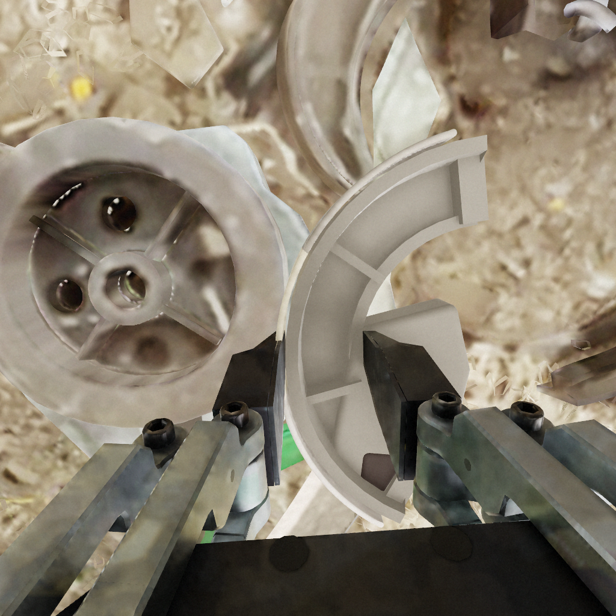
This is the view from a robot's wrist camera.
Q1. Camera-to-surface at [217, 399] range? Use inches.
A1. About 3.2 inches.

Q2. Depth to the surface at [38, 153], please. Use inches.
A2. I'd estimate 5.6 inches.

Q3. What's the additional depth of the surface at [423, 307] compared with the surface at [449, 432]? Use inches.
A3. That's about 2.5 inches.

